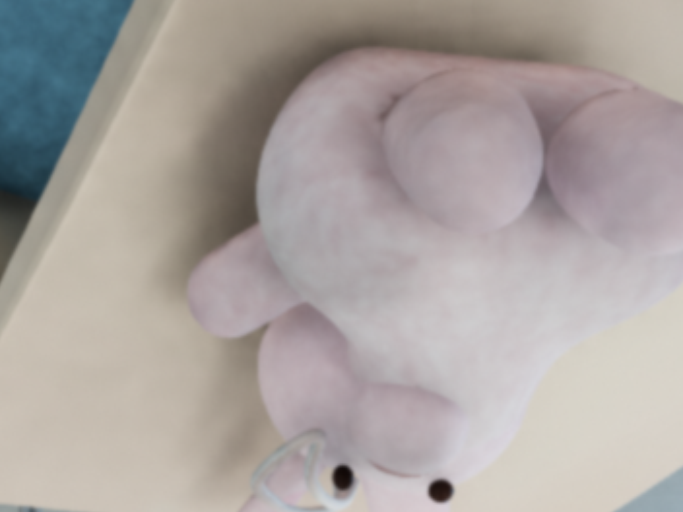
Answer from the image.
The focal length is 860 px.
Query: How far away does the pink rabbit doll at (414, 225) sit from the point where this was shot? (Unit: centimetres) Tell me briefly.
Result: Its depth is about 7.8 cm.
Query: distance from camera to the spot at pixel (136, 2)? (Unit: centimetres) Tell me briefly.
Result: I'd estimate 9.3 cm.
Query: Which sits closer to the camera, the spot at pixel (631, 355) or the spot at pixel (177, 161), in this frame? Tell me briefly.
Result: the spot at pixel (177, 161)
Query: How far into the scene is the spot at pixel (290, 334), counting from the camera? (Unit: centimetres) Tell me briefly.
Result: Around 11.0 cm.
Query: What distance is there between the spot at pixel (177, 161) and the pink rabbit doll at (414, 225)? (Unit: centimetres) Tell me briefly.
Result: 3.5 cm or so.
